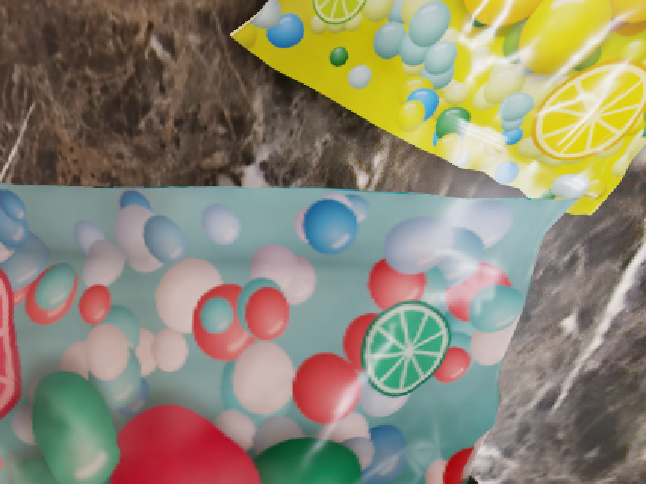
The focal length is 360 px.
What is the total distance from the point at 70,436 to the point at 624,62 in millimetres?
152

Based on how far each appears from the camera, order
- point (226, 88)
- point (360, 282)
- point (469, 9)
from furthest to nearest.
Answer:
point (226, 88), point (469, 9), point (360, 282)

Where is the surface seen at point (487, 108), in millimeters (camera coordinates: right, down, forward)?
(49, -40, 110)

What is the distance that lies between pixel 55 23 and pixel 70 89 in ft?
0.074

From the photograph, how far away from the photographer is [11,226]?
6.5 centimetres

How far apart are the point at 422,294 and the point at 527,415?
0.538 feet

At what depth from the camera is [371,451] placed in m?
0.061

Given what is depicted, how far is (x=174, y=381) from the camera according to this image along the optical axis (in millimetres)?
57

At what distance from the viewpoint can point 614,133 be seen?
4.34 inches

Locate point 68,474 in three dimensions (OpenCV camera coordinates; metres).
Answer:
(-0.044, 0.040, 0.061)

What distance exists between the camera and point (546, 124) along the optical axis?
11.0 cm

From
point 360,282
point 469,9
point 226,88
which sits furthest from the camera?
point 226,88

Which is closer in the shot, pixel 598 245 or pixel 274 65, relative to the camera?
pixel 274 65

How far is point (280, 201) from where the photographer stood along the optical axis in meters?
0.054

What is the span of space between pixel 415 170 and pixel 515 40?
5.4cm

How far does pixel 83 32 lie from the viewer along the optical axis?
12.8 centimetres

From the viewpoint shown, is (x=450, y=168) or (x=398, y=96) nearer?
(x=398, y=96)

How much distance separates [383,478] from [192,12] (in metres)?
0.149

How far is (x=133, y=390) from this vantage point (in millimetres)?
58

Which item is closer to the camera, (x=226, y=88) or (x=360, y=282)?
(x=360, y=282)

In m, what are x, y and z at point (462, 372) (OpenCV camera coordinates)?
(0.024, 0.023, 0.063)

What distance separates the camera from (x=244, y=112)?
0.136 metres

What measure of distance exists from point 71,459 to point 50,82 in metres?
0.137
